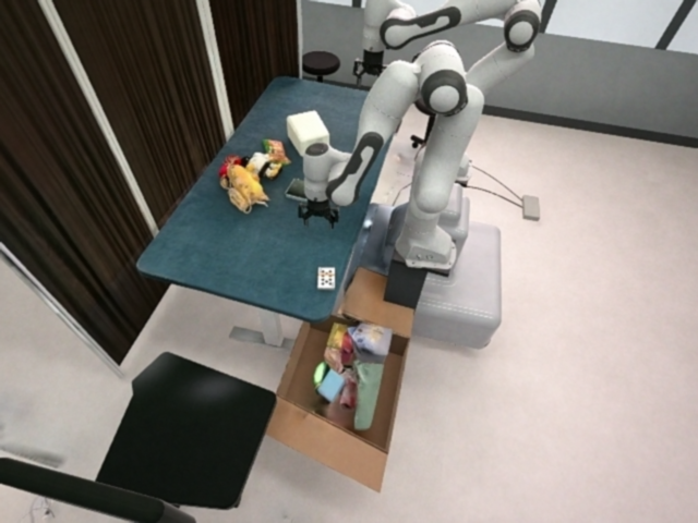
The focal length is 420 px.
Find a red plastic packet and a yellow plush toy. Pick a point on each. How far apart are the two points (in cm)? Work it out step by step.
Red plastic packet: pixel (348, 404), depth ≈ 157.3 cm
Yellow plush toy: pixel (250, 191), depth ≈ 161.8 cm
Offset in the image plane ≈ 90.0 cm
Depth offset = 161.8 - 157.3 = 4.5 cm
Distance = √(offset in the image plane² + depth offset²) = √(90.0² + 4.5²) = 90.1 cm
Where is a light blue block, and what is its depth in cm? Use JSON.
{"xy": [327, 388], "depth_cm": 155.8}
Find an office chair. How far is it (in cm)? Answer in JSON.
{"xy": [203, 425], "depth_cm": 137.7}
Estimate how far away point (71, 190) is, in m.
1.448
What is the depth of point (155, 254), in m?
1.491
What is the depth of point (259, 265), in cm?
148.1
